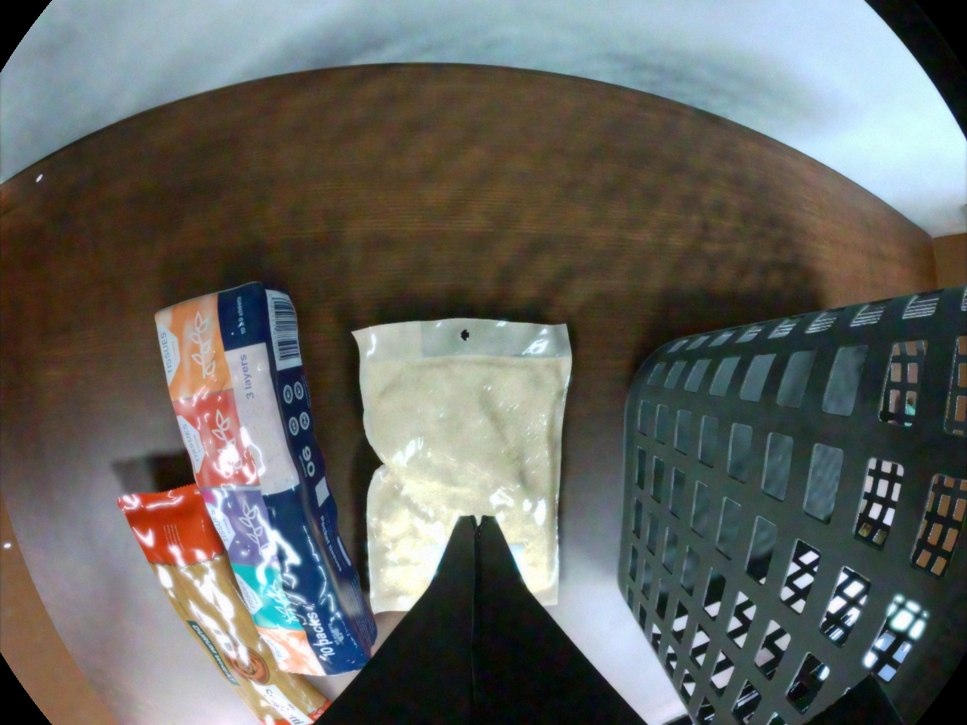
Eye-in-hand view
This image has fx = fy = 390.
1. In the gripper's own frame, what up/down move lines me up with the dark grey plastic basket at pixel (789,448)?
Down 10.1 cm
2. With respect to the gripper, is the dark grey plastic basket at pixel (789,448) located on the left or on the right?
Right
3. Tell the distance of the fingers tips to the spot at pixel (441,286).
18.3 cm
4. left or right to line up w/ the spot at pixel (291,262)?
Left
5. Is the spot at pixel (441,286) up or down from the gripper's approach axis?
Up
